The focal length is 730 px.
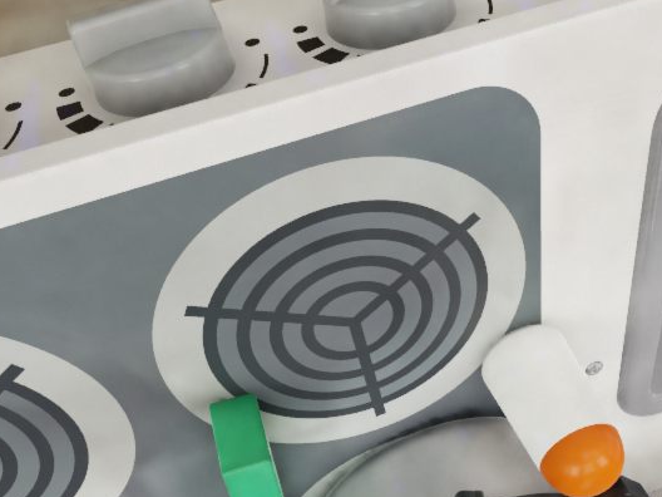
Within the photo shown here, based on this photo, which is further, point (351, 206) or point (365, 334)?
point (365, 334)

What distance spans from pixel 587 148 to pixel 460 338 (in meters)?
0.078

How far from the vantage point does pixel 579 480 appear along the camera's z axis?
213 millimetres

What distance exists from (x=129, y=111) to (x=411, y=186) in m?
0.080

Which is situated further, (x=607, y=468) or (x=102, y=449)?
(x=102, y=449)

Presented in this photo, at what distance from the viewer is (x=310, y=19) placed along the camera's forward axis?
9.60 inches

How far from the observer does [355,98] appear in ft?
0.601

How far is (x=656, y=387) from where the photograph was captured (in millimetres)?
307

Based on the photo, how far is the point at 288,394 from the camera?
24.3cm

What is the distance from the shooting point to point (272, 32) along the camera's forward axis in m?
0.242

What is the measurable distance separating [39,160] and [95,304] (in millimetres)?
41

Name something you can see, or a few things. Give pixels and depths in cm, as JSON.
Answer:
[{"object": "orange-capped white salt shaker", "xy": [563, 407], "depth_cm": 22.4}]

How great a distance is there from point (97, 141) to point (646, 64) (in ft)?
0.467

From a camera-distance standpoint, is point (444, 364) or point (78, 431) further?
point (444, 364)

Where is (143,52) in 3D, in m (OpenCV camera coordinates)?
(-0.049, -0.052, 0.215)

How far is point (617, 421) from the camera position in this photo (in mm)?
313

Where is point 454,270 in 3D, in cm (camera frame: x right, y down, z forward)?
(3.9, 0.7, 22.7)

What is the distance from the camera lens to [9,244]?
0.610 ft
